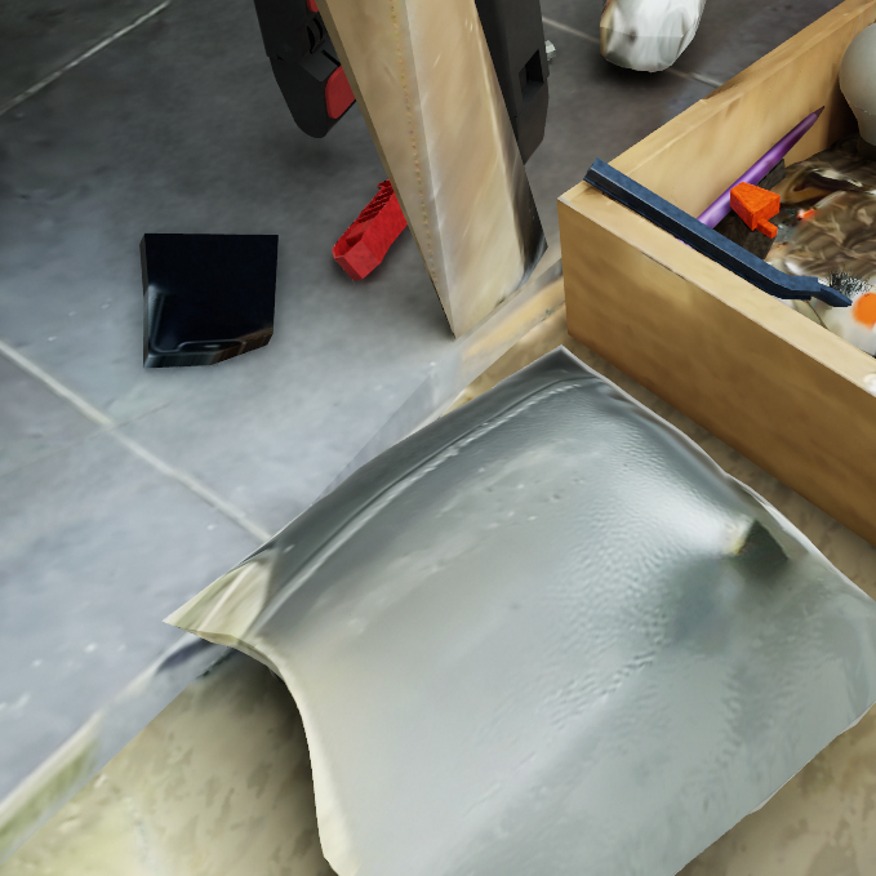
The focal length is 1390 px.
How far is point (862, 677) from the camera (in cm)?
56.6
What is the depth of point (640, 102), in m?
0.885
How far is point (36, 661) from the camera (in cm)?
65.4
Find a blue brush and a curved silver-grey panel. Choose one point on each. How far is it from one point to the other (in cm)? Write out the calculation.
Blue brush: at (650, 208), depth: about 70.4 cm
Curved silver-grey panel: at (555, 568), depth: about 57.4 cm
Offset across the image: about 17.7 cm
Depth offset = 70.4 - 57.4 = 13.0 cm
Distance = sqrt(offset across the image^2 + depth offset^2) = sqrt(17.7^2 + 13.0^2) = 22.0 cm
